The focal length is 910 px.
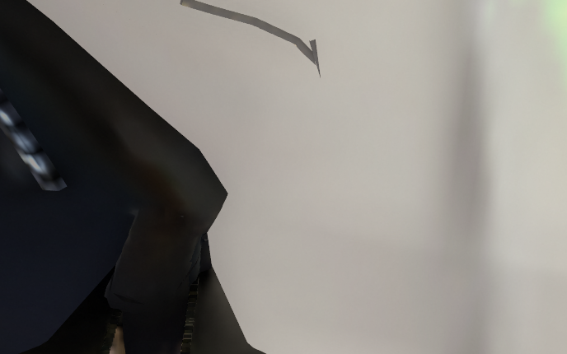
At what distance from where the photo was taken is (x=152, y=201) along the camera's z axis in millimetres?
117

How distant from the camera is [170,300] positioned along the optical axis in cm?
11.6

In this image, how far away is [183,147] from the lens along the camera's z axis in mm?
111

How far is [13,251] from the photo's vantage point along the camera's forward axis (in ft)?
0.440

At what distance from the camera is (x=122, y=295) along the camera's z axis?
114mm

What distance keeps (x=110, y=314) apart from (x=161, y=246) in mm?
11

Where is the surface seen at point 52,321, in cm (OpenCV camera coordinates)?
(-3.8, 2.4, 14.6)

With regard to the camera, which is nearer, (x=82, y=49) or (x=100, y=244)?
(x=82, y=49)

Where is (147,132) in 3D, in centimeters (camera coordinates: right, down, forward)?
(-1.6, -0.5, 10.9)

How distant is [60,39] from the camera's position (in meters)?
0.102

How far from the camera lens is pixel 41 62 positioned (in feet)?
0.339

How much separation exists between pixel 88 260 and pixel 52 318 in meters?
0.021

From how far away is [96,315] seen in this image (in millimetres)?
112

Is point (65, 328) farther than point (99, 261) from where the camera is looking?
No

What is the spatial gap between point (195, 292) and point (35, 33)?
0.131 feet

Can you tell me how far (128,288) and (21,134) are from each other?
0.024 metres

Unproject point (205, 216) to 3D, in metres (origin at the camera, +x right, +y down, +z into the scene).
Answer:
(-0.010, 0.005, 0.117)

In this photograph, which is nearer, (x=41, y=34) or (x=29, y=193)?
(x=41, y=34)

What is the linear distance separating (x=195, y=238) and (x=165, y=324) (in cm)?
1.2

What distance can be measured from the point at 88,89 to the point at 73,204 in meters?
0.022

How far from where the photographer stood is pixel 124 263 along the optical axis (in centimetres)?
11.5
